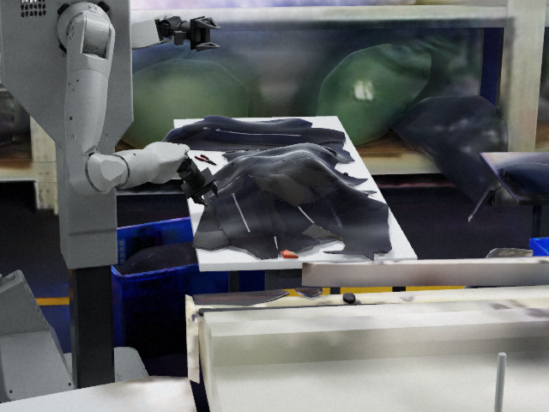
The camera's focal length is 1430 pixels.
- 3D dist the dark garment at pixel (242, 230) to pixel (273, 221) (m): 0.1
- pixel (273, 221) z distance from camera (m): 4.3
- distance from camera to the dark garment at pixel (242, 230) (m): 4.2
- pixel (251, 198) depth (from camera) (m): 4.4
